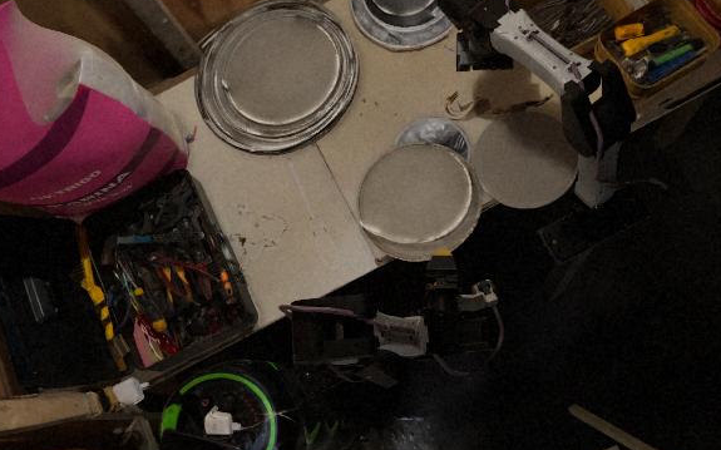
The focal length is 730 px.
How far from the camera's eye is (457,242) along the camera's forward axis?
1.468 m

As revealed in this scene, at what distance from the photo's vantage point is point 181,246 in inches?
60.38

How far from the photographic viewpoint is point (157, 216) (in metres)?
1.565

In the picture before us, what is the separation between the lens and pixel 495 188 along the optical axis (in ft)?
4.862

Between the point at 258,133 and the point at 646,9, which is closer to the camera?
the point at 646,9

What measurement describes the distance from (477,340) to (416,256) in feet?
0.925

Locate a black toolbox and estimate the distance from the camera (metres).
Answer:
(24, 248), 1.415 metres

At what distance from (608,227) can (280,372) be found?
73.6cm

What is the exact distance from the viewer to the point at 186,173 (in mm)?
1558

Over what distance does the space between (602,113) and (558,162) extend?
0.390 m

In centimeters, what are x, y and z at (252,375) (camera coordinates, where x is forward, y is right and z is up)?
(146.1, -21.7, -30.4)

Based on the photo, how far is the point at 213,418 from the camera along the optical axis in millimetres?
1432

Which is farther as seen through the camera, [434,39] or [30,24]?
[434,39]

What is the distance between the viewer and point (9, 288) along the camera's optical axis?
1331 millimetres

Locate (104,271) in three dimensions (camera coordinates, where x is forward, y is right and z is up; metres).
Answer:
(1.521, -0.536, -0.097)

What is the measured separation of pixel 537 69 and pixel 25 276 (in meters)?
1.003

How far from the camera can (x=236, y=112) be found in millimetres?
1613

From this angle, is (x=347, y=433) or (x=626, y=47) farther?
(x=347, y=433)
